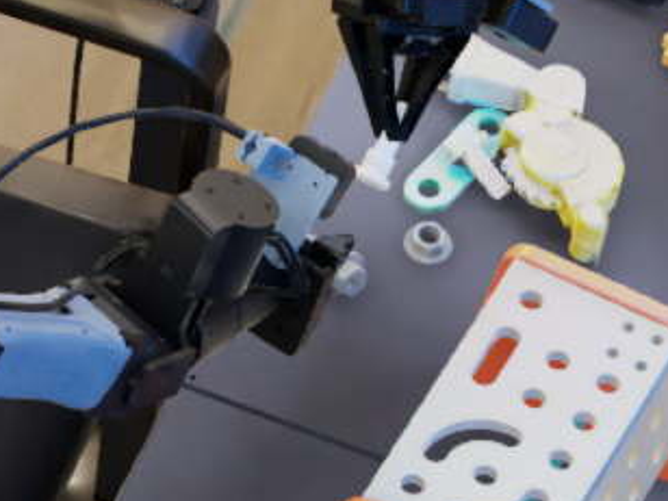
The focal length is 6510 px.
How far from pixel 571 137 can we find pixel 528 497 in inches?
15.27

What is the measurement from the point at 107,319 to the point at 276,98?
4.675ft

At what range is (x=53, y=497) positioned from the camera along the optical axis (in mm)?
4413

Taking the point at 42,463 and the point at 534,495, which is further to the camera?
the point at 42,463

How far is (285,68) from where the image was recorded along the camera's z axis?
5355 millimetres

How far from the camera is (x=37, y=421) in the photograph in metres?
4.42

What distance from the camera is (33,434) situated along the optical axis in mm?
4417

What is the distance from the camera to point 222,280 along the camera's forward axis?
3.97 m

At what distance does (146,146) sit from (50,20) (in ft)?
0.97

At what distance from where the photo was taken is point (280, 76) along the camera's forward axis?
534.8cm

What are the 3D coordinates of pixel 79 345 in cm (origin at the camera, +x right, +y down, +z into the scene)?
(-15.2, 5.7, 387.4)

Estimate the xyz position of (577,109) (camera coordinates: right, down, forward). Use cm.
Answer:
(16.5, -9.6, 440.9)

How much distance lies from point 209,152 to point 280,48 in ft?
2.85

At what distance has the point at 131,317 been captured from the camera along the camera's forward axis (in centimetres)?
395.3

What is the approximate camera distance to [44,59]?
5.34m
